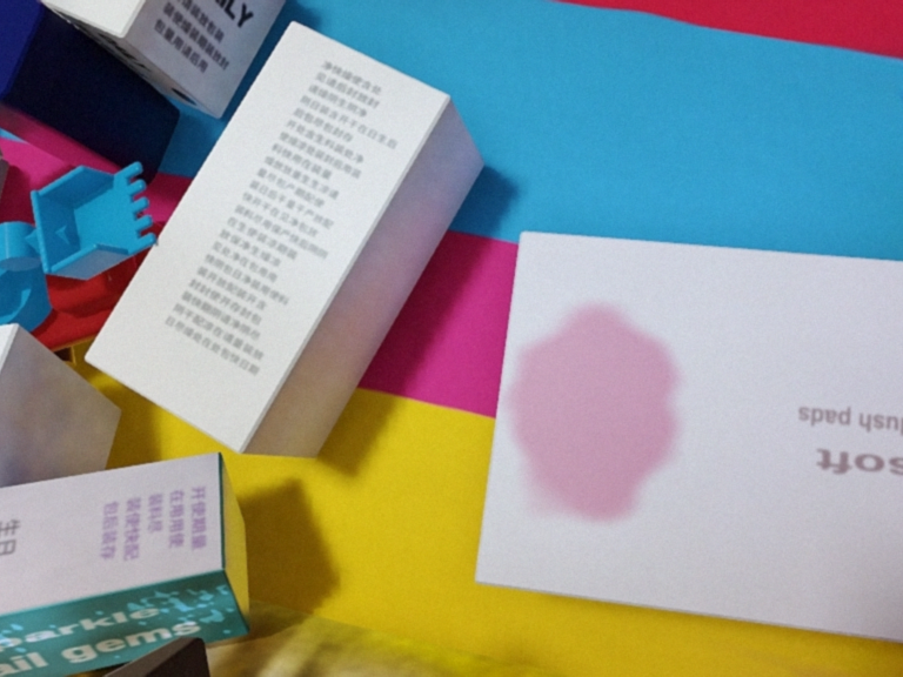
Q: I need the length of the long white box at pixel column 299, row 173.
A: 84 mm
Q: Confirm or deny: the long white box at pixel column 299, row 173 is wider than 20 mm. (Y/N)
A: Y
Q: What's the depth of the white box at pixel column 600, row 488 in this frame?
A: 152 mm
